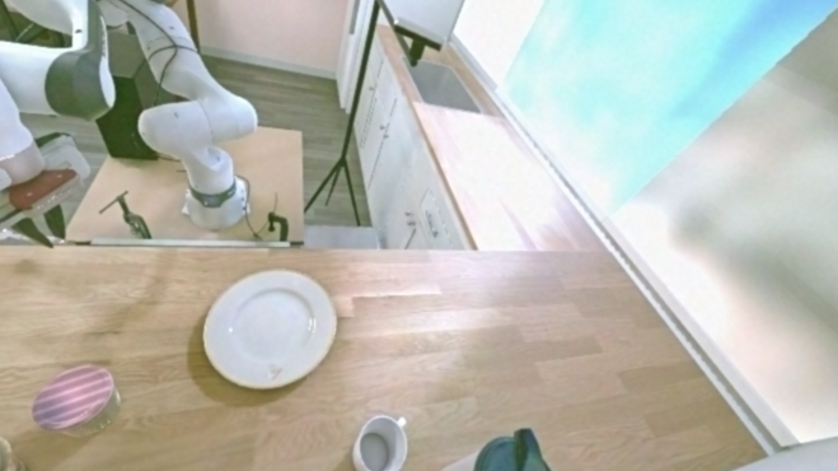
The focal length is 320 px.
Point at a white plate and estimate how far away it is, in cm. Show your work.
Location: (267, 349)
Endpoints: (205, 328), (335, 328)
Size in the image = 335 - 205 = 130 px
Actual size ≈ 25.5 cm
Distance from the camera = focal length × actual size / size in the image = 320 × 25.5 / 130 = 62.8 cm
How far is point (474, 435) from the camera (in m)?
0.668
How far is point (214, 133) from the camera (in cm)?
77.7
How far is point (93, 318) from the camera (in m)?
0.616
